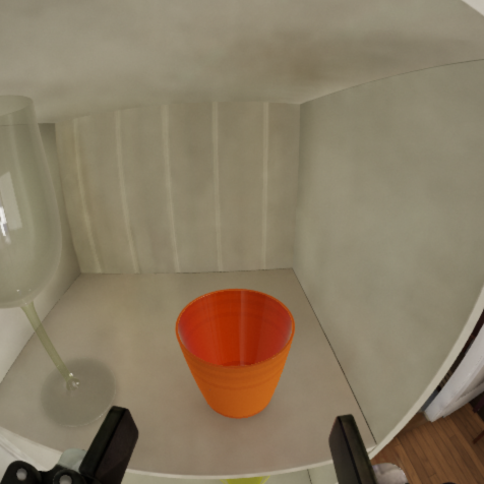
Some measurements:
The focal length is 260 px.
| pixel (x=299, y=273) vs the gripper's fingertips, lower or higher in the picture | higher |
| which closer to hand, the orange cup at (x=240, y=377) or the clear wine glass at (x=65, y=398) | the orange cup |
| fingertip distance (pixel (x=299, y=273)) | 27 cm |
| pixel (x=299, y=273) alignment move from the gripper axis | right: 8 cm, down: 4 cm |
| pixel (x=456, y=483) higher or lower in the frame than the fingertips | lower |
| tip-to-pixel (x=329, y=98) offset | right: 8 cm, up: 17 cm, forward: 16 cm |
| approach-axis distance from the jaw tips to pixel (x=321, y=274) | 17 cm |
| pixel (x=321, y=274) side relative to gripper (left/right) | right |
